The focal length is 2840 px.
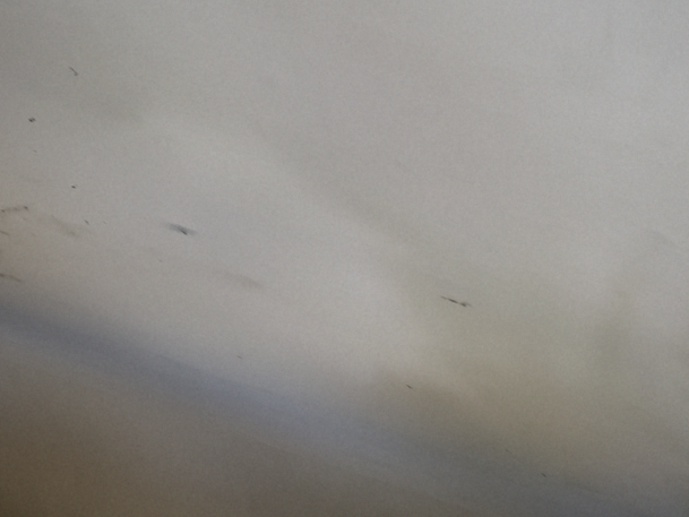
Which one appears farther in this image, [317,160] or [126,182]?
[126,182]

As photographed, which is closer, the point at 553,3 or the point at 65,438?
the point at 553,3

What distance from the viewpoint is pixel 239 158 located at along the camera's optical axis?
3.646ft

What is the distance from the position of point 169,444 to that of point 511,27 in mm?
465

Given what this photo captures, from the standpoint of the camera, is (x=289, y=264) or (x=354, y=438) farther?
(x=354, y=438)

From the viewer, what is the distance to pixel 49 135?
1149 mm

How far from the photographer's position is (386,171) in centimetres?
108.0

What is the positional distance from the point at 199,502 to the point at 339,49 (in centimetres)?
46.0

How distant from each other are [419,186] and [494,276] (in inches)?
2.43

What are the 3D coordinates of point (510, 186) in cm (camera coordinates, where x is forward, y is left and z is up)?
(105.7, -6.2, 2.7)

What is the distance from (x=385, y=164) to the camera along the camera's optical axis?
1.07 m

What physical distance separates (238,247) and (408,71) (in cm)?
18.7

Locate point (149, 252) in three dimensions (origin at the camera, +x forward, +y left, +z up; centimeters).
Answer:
(120.9, 8.3, 0.2)

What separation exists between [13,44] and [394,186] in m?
0.16

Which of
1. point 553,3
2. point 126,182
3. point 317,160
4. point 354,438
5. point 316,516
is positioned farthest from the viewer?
point 316,516

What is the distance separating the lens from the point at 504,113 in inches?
39.95

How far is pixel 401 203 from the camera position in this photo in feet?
3.60

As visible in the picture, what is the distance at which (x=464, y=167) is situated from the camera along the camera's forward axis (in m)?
1.06

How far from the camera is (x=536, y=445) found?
123.9 centimetres

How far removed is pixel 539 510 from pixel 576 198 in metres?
0.28

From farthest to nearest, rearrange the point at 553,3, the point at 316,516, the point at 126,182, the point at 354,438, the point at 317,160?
the point at 316,516 > the point at 354,438 > the point at 126,182 > the point at 317,160 > the point at 553,3

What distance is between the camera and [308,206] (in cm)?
112.5

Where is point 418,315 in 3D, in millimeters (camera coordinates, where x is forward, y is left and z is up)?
(1172, -30, -23)
